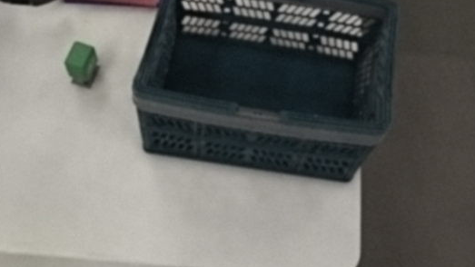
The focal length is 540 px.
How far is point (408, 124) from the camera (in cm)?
165.1
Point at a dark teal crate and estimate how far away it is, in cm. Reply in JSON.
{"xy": [309, 105], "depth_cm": 81.4}
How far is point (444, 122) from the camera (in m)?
1.655
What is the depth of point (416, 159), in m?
1.608
